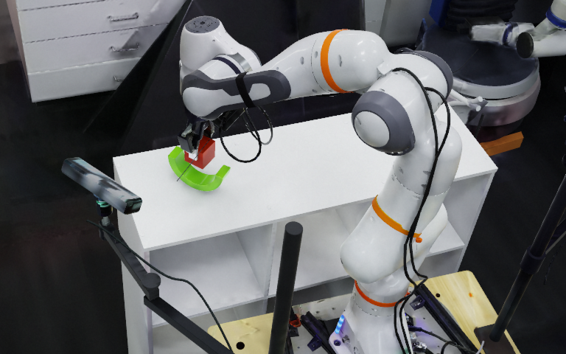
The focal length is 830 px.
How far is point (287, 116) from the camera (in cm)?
328.6
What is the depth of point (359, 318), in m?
1.747
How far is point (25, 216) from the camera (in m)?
3.017
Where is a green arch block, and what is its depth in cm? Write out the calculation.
Pixel: (200, 182)
Edges: (168, 160), (222, 181)
Span in the image = sqrt((222 - 168)^2 + (181 - 160)^2) = 58 px
Physical span: about 14.1 cm
Depth = focal length * physical span / span in the image = 830 * 14.1 / 58 = 201.8 cm
